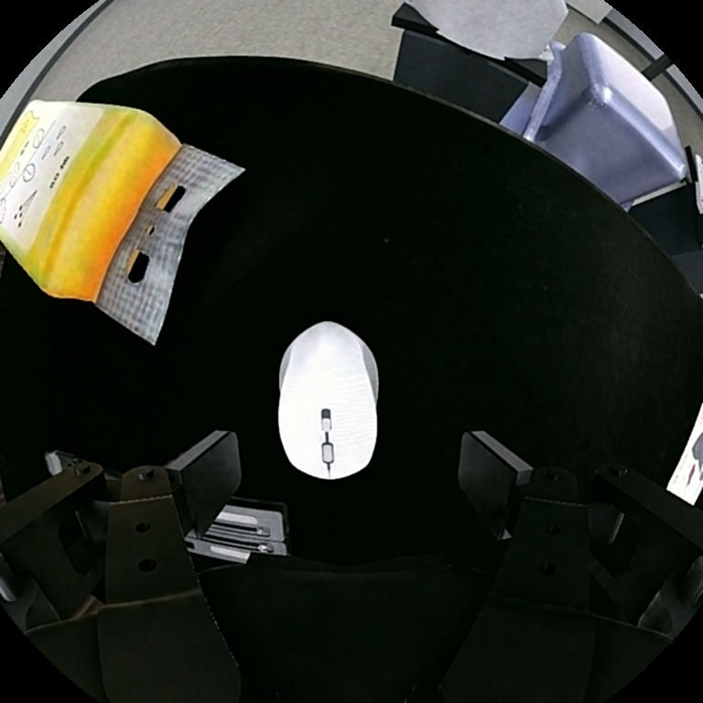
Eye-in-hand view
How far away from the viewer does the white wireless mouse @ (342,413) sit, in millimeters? I'd say 165 millimeters.
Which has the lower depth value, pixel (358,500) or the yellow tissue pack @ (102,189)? Going with the yellow tissue pack @ (102,189).
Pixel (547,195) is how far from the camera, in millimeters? Approximately 187 millimeters.
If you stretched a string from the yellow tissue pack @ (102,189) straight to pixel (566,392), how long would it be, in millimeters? It's about 357 millimeters.
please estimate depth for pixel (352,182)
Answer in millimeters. The camera is 185 millimeters from pixel (352,182).
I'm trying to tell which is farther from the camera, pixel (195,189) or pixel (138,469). Pixel (195,189) is the more distant one.
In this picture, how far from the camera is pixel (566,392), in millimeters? I'd say 198 millimeters.
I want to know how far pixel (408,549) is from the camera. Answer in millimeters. The depth is 204 millimeters.
